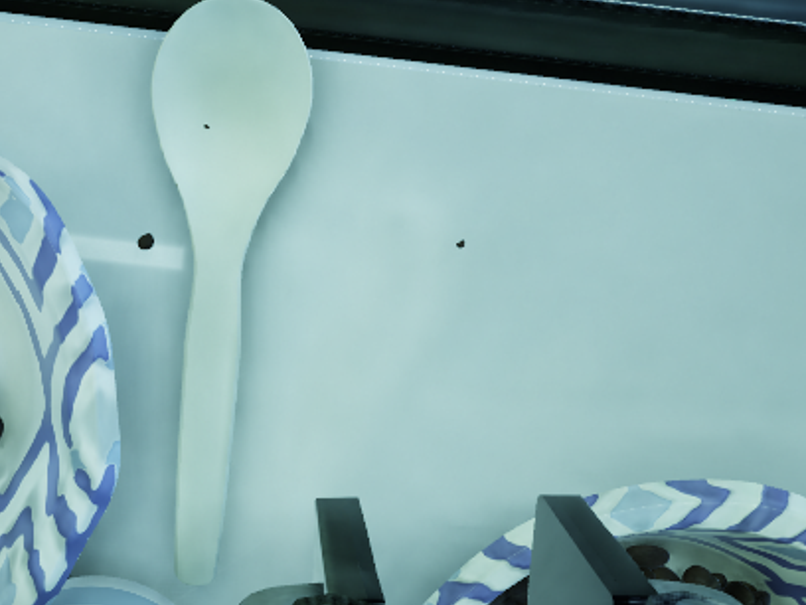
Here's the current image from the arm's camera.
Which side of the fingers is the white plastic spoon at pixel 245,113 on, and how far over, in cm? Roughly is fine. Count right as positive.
-3
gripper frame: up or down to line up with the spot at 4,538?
down
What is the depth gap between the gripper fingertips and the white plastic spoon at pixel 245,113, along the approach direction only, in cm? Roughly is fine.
10
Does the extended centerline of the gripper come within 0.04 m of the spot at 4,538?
No.
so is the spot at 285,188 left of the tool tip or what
Yes.
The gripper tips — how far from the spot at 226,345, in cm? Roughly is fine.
10
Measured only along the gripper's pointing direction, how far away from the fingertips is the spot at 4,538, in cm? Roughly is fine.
8
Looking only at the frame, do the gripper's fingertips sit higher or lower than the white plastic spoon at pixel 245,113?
Lower.
